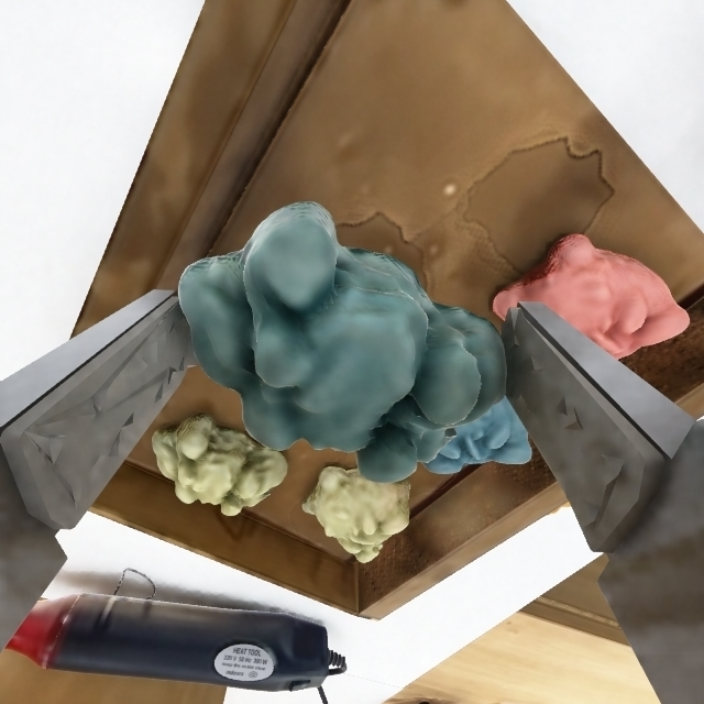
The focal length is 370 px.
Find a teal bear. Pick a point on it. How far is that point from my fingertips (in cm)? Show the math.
Where the fingertips would meet: pixel (345, 335), depth ~ 7.3 cm
Teal bear: pixel (382, 350), depth ~ 5.0 cm
Ahead = object depth - fingertip depth = 5.0 - 7.3 = -2.3 cm
Right of the fingertips ~ 0.5 cm
Down from the fingertips ~ 0.3 cm
Total distance = sqrt(ahead**2 + right**2 + down**2) = sqrt((-2.3)**2 + 0.5**2 + 0.3**2) = 2.4 cm
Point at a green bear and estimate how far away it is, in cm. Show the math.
Location: (222, 457)
Opposite edges: (152, 435), (268, 495)
Size in the image = sqrt((268 - 152)**2 + (495 - 435)**2) = 131 px
Real size ~ 5.8 cm
Distance from the camera = focal length * real size / size in the image = 370 * 5.8 / 131 = 16.4 cm
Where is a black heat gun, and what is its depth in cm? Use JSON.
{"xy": [113, 642], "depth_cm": 24.7}
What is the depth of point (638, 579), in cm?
3.8
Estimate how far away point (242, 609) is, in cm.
30.9
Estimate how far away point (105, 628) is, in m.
0.25
